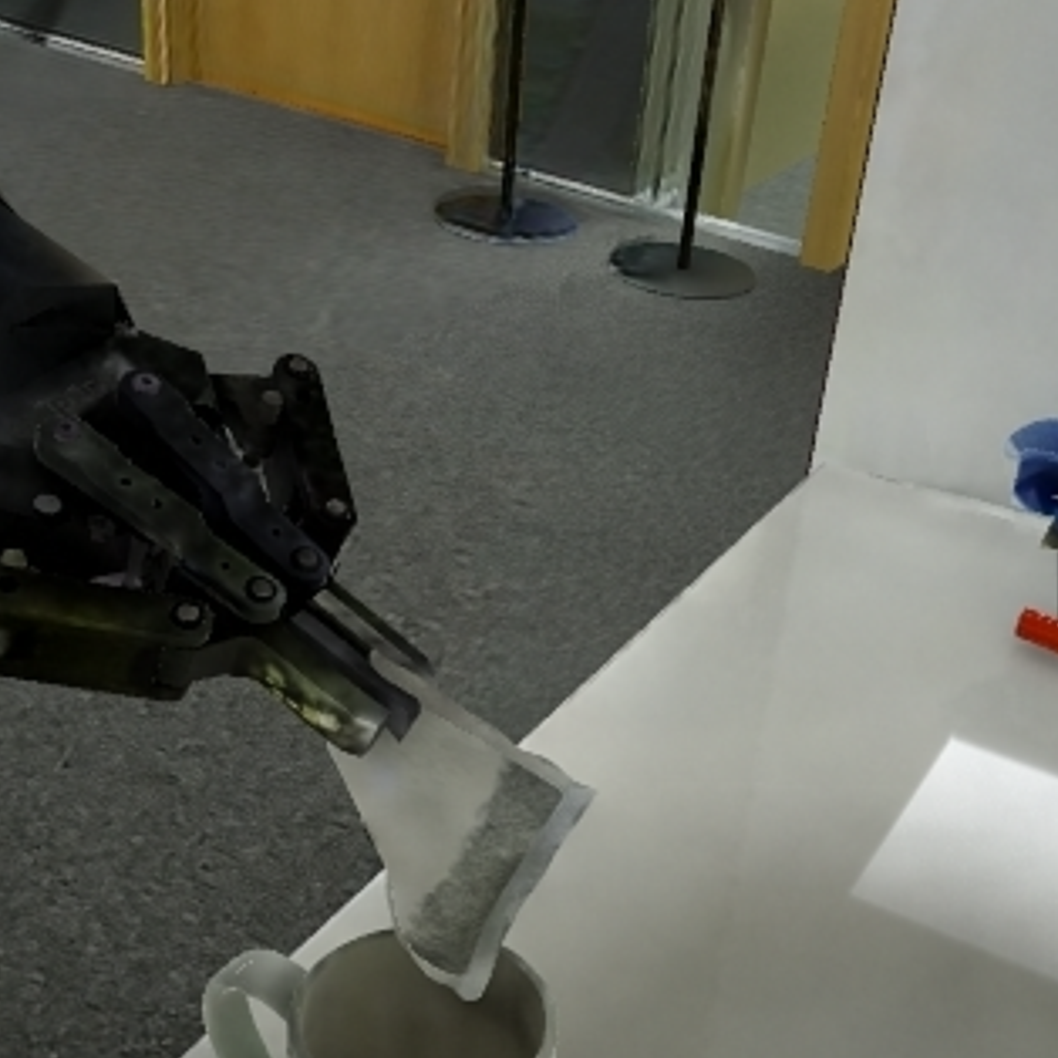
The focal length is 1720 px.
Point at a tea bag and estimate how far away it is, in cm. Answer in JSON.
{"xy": [463, 857], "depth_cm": 40.0}
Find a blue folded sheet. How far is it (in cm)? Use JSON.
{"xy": [1046, 483], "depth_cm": 82.6}
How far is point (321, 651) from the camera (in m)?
0.393
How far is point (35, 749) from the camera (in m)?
2.130
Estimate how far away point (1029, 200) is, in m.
0.894
